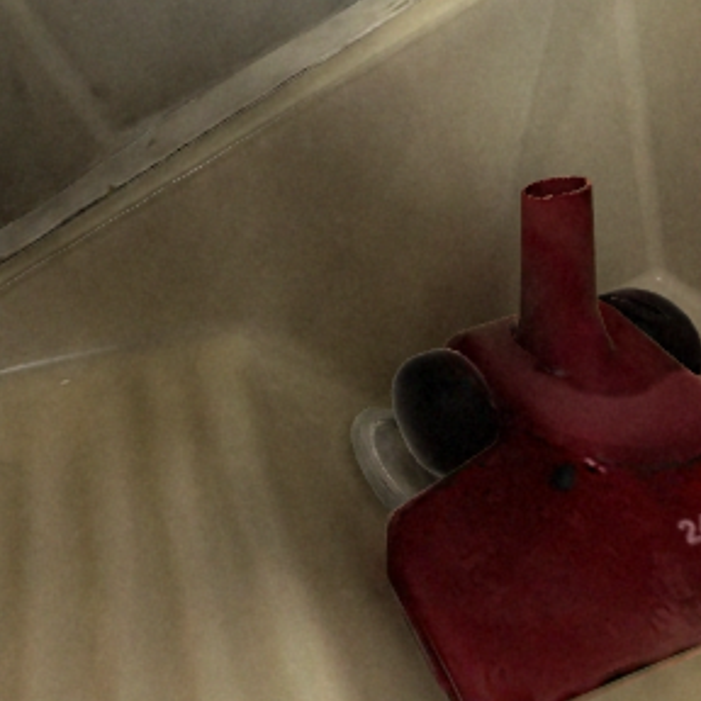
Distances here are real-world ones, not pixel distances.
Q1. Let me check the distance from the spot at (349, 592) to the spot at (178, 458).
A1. about 3.0 in

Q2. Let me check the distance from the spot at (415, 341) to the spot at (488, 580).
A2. about 5.5 in

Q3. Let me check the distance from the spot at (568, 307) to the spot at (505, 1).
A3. about 5.0 in

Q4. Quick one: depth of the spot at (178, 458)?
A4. about 9.3 in

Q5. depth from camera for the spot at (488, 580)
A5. about 8.9 in

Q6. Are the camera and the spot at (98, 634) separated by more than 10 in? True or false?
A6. false

